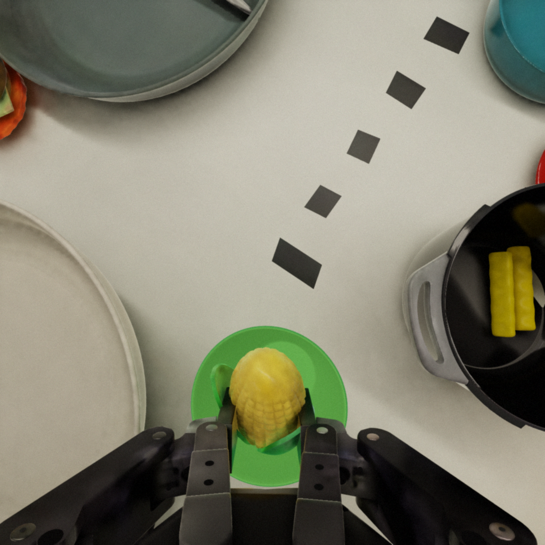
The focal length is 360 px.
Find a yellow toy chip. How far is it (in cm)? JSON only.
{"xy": [499, 321], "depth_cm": 22.7}
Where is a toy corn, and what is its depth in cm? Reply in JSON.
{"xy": [263, 415], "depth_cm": 14.7}
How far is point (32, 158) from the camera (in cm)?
29.4
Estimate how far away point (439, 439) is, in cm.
23.8
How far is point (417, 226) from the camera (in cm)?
25.2
